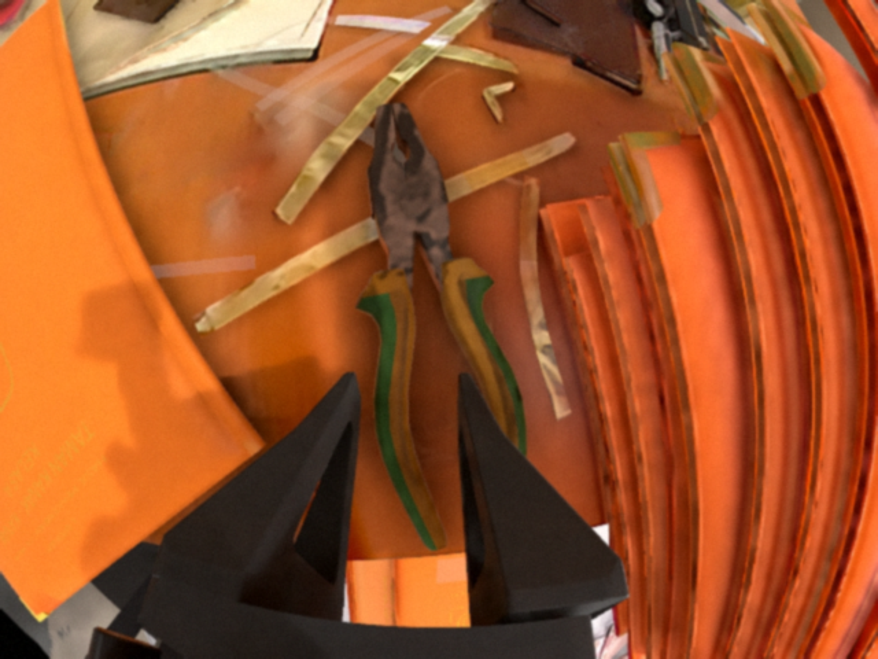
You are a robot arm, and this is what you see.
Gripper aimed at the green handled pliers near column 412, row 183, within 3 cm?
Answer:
no
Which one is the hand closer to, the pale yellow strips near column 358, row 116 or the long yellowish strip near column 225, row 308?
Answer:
the long yellowish strip
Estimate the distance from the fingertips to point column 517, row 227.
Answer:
about 8.3 cm
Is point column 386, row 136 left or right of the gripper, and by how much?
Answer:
1.0 cm to the left
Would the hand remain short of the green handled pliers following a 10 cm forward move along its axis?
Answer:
no
